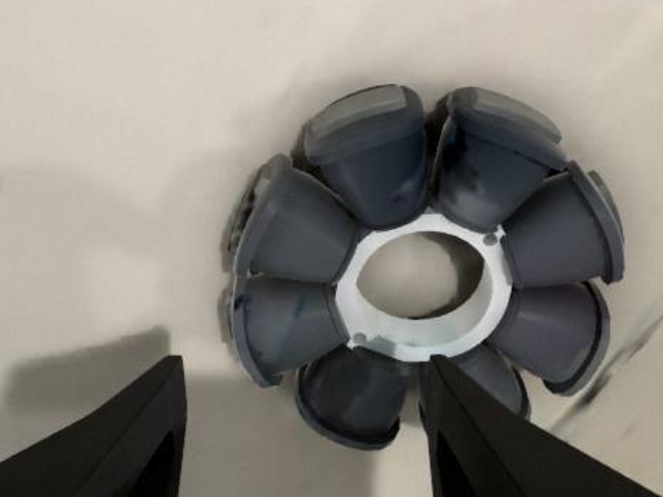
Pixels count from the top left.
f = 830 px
What's the distance from my viewpoint to the spot at pixel [403, 139]? Use a full sentence.
Along the camera's viewing axis, the spot at pixel [403, 139] is 16.2cm out.
How much distance lies between the spot at pixel [577, 300] and the spot at pixel [503, 260], point to point? Use a full sentence.
From the spot at pixel [577, 300] to the spot at pixel [503, 260] it is 2.1cm.
Depth-wise, the spot at pixel [176, 390] or the spot at pixel [126, 402]: which comes first? Use a full sentence.
The spot at pixel [176, 390] and the spot at pixel [126, 402] differ in depth, and the closer of them is the spot at pixel [126, 402].
depth of the spot at pixel [480, 159]
Use a full sentence.
The spot at pixel [480, 159] sits 16.4cm from the camera.
Depth estimate for the spot at pixel [257, 283], please. Use a full sentence.
Looking through the camera, the spot at pixel [257, 283] is about 18.7cm away.
is the spot at pixel [503, 260] further away than 30cm from cam
No.
What depth does the camera see the spot at pixel [577, 300] at? Use a full sentence.
The distance from the camera to the spot at pixel [577, 300] is 18.6cm.
how far is the spot at pixel [480, 159] from the spot at pixel [126, 402] in real life
Use a full sentence.
As the crow flies, the spot at pixel [126, 402] to the spot at pixel [480, 159] is 8.2cm.
